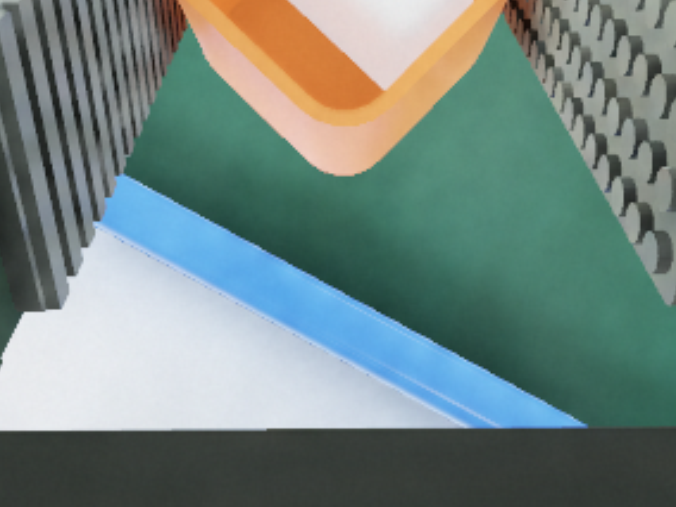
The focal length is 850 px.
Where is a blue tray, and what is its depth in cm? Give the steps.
Location: (158, 229)
Edges: (324, 349), (352, 298)
Apparent size = √((352 - 324)² + (349 - 298)²) = 58 px
True size ≈ 1.2 cm
Distance = focal length · true size / apparent size = 850 · 1.2 / 58 = 17.6 cm
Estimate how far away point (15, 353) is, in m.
0.188
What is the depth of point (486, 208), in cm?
19.9
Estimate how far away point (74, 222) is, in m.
0.066
